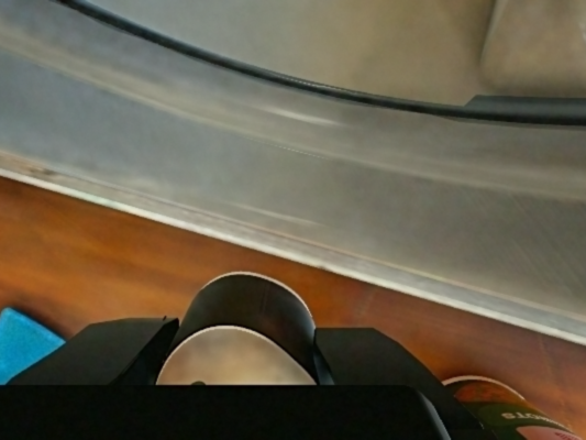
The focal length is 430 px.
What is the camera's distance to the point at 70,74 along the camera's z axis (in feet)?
0.40

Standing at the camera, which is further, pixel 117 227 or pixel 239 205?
pixel 117 227

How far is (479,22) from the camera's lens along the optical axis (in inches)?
4.43

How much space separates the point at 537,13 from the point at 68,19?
108 mm

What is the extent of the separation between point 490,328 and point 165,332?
0.18 metres

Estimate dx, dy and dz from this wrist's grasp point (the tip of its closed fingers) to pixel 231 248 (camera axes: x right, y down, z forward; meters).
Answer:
(-0.022, -0.015, 0.130)

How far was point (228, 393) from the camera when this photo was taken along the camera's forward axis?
0.02m

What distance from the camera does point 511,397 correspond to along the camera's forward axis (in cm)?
18.5

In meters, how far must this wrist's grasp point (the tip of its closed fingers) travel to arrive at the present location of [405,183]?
0.07

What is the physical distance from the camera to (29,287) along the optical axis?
221 mm

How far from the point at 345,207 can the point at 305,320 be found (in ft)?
0.16

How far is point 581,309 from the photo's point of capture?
106mm

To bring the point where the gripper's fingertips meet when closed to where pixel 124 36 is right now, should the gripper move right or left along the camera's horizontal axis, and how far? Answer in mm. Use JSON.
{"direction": "left", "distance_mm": 35}

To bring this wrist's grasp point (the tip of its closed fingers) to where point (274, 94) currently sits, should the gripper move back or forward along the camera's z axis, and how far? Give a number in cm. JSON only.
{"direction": "forward", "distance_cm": 3.0}

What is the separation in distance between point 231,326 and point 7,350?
19.9 centimetres

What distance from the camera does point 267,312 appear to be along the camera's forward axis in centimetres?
8.1

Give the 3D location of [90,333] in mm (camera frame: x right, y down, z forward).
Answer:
(-35, 20, 74)

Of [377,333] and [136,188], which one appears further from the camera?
[136,188]

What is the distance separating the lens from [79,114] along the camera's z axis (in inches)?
4.89

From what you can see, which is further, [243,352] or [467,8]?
[467,8]

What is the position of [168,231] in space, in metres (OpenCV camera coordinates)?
(-0.065, 0.006, 0.221)

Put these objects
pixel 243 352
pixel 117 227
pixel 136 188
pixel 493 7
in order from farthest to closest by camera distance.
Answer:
1. pixel 117 227
2. pixel 136 188
3. pixel 493 7
4. pixel 243 352

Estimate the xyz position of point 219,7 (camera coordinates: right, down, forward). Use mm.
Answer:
(-21, -60, 120)

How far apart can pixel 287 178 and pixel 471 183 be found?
0.05m

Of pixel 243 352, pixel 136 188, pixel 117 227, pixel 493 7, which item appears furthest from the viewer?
pixel 117 227

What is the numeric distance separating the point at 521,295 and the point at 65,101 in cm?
13.7

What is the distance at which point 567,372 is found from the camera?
0.21 meters
